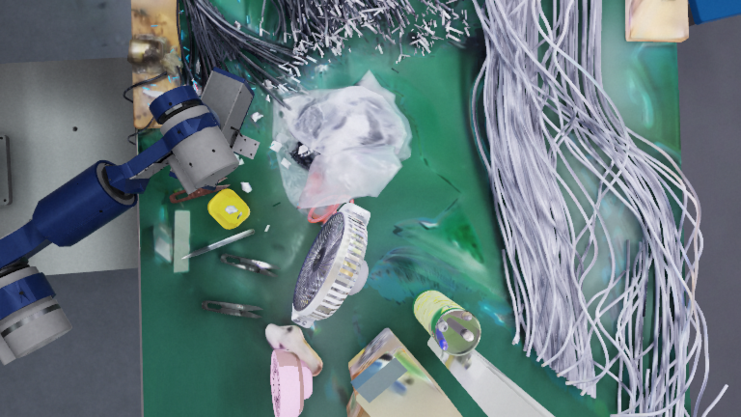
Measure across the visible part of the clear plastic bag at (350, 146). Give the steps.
Real span ~ 24.3 cm
Edge pixels: (276, 160), (411, 135)
Apparent span = sqrt((411 - 276)**2 + (160 - 135)**2) = 137 px
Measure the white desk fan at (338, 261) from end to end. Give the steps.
Real span ~ 19.8 cm
Edge pixels: (306, 327), (365, 209)
Apparent span = sqrt((365 - 306)**2 + (327 - 209)**2) = 132 px
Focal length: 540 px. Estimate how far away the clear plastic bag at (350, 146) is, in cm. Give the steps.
Depth = focal length * real span / apparent span = 540 * 24.3 / 137 = 95.8 cm
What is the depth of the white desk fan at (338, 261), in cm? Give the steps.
Depth = focal length * real span / apparent span = 540 * 19.8 / 132 = 81.0 cm
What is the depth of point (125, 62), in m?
1.323
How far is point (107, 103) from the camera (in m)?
1.317
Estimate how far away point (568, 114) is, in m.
0.959
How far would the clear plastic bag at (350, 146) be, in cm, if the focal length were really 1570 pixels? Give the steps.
Depth = focal length * real span / apparent span = 1570 * 24.3 / 137 = 278.5 cm
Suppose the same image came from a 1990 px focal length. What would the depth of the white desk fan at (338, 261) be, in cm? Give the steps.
Depth = focal length * real span / apparent span = 1990 * 19.8 / 132 = 298.5 cm
